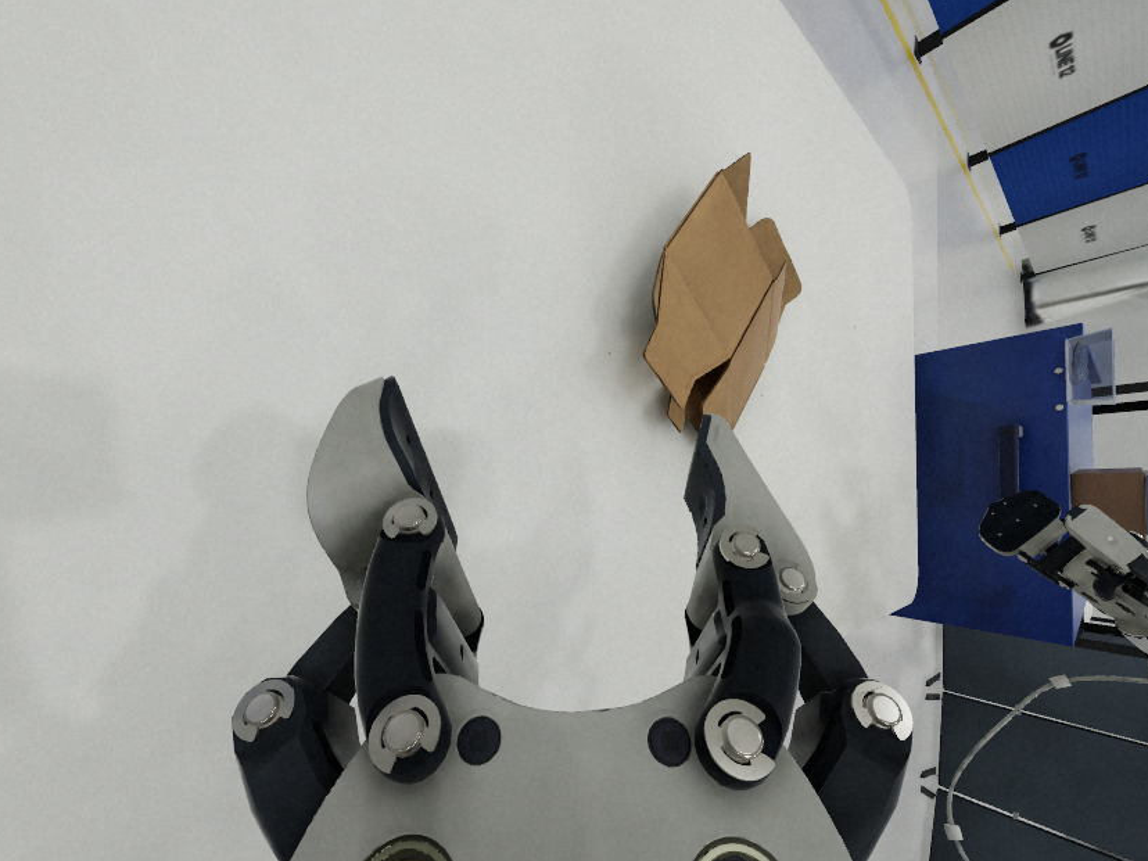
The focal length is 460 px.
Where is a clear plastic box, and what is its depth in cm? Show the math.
Pixel: (1083, 386)
Edge pixels: (1089, 332), (1091, 404)
Size in the image = √((1091 − 1089)² + (404 − 332)²) = 72 px
Physical size ≈ 8.9 cm
Depth = focal length × physical size ÷ size in the image = 460 × 8.9 ÷ 72 = 56.9 cm
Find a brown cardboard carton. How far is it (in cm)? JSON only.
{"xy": [731, 309], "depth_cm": 28.1}
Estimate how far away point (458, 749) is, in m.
0.062
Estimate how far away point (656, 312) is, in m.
0.236
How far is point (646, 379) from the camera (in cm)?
28.9
